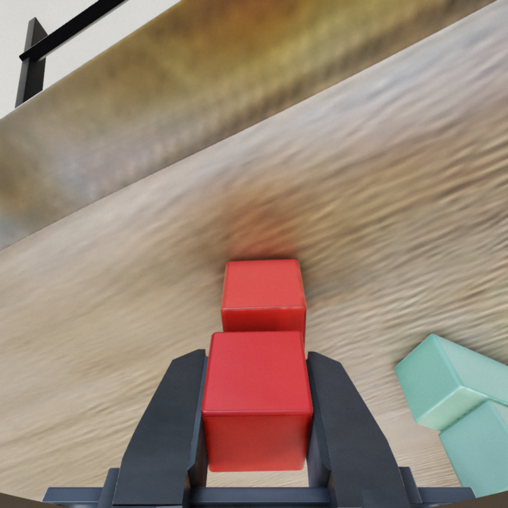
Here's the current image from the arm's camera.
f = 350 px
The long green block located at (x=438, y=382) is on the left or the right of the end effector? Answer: Right.
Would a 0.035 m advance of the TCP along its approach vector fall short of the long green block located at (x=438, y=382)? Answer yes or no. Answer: No.
